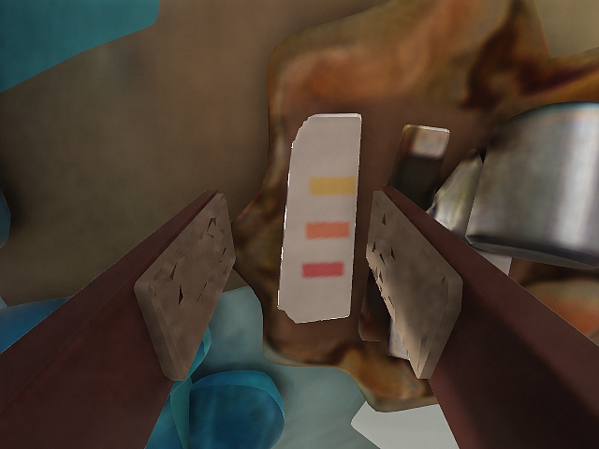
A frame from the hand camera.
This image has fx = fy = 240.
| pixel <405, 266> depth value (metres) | 0.046 |
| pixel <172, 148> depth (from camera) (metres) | 0.097 |
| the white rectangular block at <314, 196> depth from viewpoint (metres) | 0.082 |
